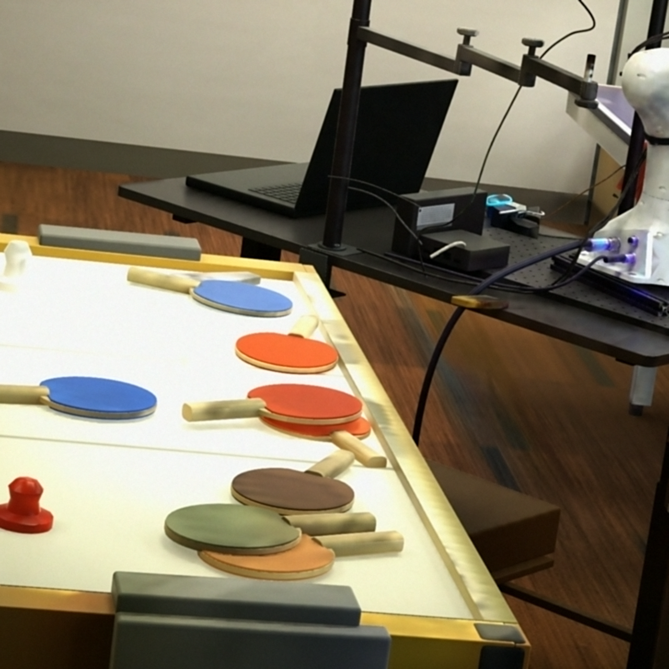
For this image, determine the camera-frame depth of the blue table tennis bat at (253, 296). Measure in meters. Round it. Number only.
4.1
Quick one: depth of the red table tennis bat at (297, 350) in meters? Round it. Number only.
3.9
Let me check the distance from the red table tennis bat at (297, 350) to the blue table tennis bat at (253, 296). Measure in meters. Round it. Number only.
0.3
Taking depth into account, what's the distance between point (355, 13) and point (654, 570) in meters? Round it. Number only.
1.1
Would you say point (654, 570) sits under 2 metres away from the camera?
no
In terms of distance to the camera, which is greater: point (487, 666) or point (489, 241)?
point (489, 241)
